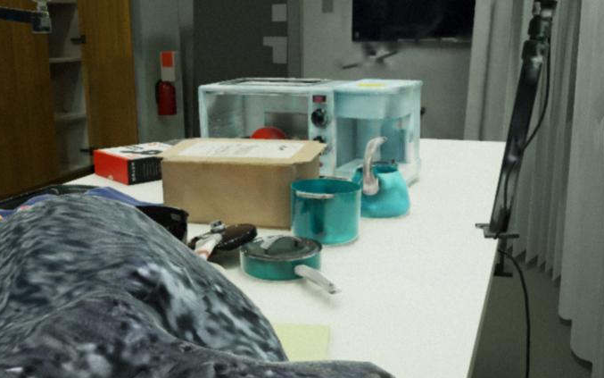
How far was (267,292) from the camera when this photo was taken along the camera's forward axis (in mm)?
872

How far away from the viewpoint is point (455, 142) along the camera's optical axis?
1960 millimetres

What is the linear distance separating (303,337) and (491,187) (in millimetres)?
808

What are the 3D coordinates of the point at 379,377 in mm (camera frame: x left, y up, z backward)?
(-46, -112, -416)

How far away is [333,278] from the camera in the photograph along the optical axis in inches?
36.20

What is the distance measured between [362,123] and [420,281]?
619 millimetres

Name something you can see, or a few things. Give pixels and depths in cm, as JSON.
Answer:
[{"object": "black pot lid", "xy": [223, 244], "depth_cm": 94.4}, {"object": "teal toy pot", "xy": [316, 213], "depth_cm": 103.6}]

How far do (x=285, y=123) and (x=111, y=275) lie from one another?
1181 mm

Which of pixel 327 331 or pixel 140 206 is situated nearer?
pixel 327 331

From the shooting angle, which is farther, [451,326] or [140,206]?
[140,206]

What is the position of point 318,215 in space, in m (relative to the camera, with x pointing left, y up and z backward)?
(-0.024, -0.040, -1.036)

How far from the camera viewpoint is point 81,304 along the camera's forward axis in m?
0.416

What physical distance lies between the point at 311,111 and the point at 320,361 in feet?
3.287

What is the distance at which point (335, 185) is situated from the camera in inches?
44.65

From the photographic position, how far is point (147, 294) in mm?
448

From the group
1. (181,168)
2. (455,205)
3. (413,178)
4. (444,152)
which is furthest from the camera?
(444,152)

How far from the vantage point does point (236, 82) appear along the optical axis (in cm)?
163.9

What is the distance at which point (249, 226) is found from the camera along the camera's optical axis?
1008mm
